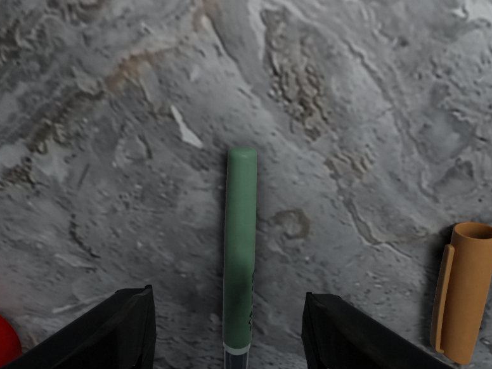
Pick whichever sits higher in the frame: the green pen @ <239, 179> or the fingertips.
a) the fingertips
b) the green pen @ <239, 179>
b
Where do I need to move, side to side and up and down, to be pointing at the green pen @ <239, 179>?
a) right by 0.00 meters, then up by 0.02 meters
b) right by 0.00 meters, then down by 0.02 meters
a
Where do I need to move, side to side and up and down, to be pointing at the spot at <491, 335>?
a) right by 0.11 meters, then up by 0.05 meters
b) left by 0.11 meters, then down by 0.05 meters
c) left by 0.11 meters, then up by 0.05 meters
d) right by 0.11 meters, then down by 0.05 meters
d
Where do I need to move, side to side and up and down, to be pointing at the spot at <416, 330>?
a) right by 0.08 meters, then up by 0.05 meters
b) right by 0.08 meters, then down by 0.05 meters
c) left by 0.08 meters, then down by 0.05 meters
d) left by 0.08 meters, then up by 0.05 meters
b
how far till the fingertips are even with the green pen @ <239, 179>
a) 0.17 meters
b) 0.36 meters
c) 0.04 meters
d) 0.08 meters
c
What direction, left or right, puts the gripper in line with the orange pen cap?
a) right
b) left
a
